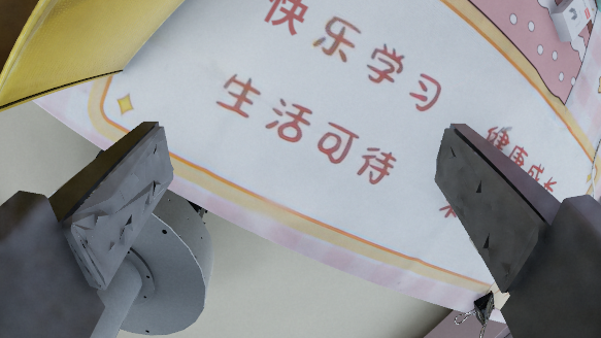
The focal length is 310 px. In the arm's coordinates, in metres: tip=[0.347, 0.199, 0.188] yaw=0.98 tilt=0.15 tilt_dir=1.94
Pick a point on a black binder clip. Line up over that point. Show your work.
Black binder clip: pixel (481, 309)
Going straight down, the gripper lands at: (284, 84)
Gap right in the picture ≈ 0.234 m
Gap up in the picture ≈ -0.255 m
Picture right, in the arm's axes = (cos(yaw), sin(yaw)) = (cos(0.98), sin(0.98)) = (0.557, 0.830)
Picture up, in the arm's axes = (-sin(yaw), cos(yaw)) = (-0.830, 0.557)
Move = gap right * picture right + gap up * picture up = 0.234 * (0.557, 0.830) + (-0.255) * (-0.830, 0.557) = (0.342, 0.052) m
New position = tip + move = (0.347, 0.199) + (0.342, 0.052) = (0.689, 0.251) m
Distance to move = sqrt(0.342^2 + 0.052^2) = 0.346 m
Lined up before moving (within 0.02 m)? 0.346 >= 0.02, so no
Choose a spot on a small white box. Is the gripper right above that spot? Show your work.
Small white box: pixel (565, 12)
Going straight down, the gripper lands at: (284, 84)
Gap right in the picture ≈ 0.236 m
Gap up in the picture ≈ 0.074 m
Picture right, in the arm's axes = (cos(yaw), sin(yaw)) = (cos(0.98), sin(0.98)) = (0.557, 0.830)
Picture up, in the arm's axes = (-sin(yaw), cos(yaw)) = (-0.830, 0.557)
Move = gap right * picture right + gap up * picture up = 0.236 * (0.557, 0.830) + 0.074 * (-0.830, 0.557) = (0.070, 0.237) m
New position = tip + move = (0.347, 0.199) + (0.070, 0.237) = (0.417, 0.436) m
Distance to move = sqrt(0.070^2 + 0.237^2) = 0.247 m
Lined up (within 0.02 m)? 0.247 >= 0.02, so no
